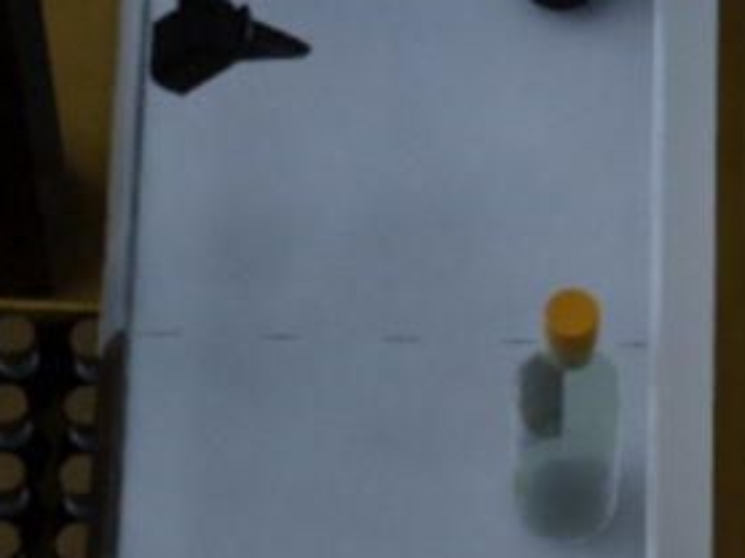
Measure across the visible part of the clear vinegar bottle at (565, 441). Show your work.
Real size: about 6.7 cm
Opposite edges: (511, 441), (618, 441)
Size in the image = 618 - 511 = 107 px
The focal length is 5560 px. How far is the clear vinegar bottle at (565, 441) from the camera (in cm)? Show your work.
Distance = focal length * real size / size in the image = 5560 * 6.7 / 107 = 348.1 cm
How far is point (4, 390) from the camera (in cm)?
461.4
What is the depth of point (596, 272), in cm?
365.5
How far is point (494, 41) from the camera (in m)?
3.732
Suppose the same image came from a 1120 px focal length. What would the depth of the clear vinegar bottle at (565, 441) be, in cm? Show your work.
Distance = focal length * real size / size in the image = 1120 * 6.7 / 107 = 70.1 cm
